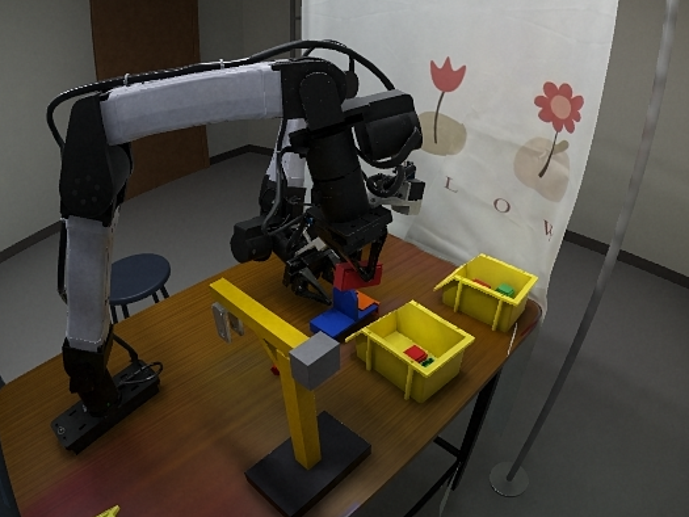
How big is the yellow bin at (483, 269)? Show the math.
Physical size ≈ 16.5 cm
Edges: (451, 273), (524, 308)
Size in pixels = √((524 − 451)² + (308 − 273)²) = 81 px
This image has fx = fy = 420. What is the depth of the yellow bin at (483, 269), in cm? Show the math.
Distance from the camera = focal length × physical size / size in pixels = 420 × 16.5 / 81 = 85.6 cm
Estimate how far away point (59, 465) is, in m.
0.473
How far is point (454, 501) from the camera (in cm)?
122.4
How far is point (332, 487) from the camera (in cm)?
50.2
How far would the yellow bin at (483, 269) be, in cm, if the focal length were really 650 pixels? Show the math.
Distance from the camera = focal length × physical size / size in pixels = 650 × 16.5 / 81 = 132.4 cm
